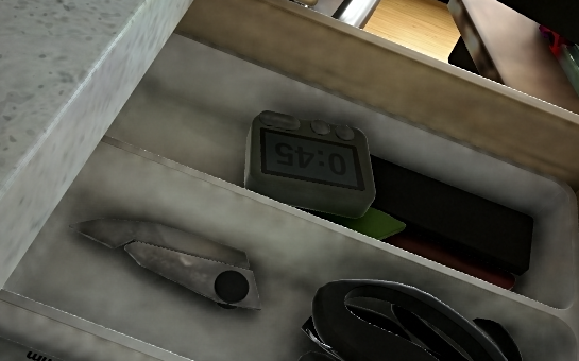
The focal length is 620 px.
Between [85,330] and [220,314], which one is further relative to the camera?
[220,314]

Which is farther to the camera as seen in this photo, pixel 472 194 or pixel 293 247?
pixel 472 194

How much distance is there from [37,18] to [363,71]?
209mm

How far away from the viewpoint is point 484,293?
1.039 feet

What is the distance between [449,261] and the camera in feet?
1.20

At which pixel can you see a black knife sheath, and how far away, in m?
(511,244), 0.374 m

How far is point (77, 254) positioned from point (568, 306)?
0.26m

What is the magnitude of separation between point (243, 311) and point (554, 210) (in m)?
0.20

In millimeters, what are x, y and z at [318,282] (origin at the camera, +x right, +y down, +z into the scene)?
(16, 55, 337)

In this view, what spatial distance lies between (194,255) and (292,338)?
0.218 feet

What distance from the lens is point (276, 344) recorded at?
31.4cm

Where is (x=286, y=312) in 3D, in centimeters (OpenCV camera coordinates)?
(-0.2, 6.9, 32.7)

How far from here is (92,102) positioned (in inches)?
7.57

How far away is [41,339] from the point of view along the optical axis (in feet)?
0.85

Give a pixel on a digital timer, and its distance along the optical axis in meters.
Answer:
[336, 152], 0.355 meters

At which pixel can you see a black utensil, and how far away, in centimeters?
[374, 345], 27.9 centimeters

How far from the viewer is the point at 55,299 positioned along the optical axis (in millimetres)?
298

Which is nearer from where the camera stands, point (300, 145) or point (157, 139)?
point (300, 145)

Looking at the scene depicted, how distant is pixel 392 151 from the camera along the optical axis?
390 millimetres

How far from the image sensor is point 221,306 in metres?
0.32
